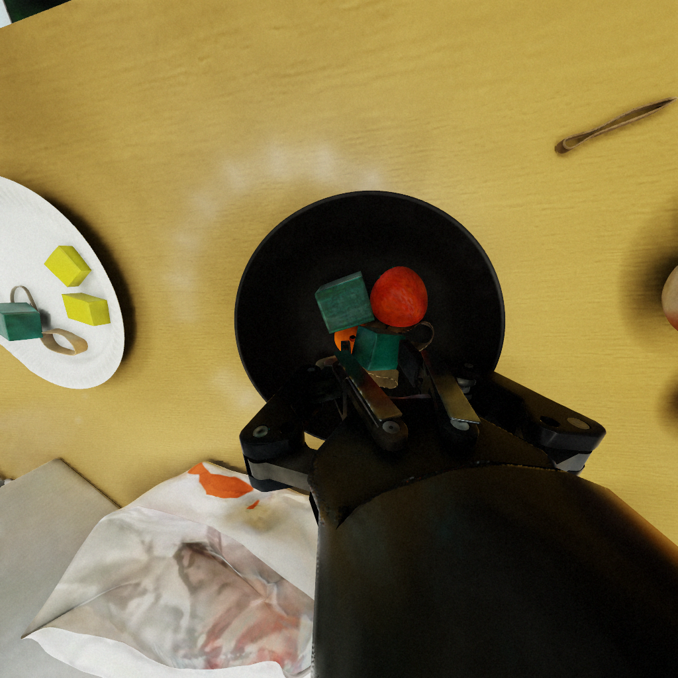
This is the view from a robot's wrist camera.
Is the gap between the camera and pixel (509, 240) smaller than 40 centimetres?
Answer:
Yes.
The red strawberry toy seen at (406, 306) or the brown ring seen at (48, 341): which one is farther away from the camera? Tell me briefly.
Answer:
The brown ring.
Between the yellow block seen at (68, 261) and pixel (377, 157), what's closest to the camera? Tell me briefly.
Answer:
Looks like pixel (377, 157).
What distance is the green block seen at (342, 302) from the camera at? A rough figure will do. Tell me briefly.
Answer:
15 centimetres.
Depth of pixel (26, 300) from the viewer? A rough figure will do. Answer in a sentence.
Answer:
I'd estimate 24 centimetres.
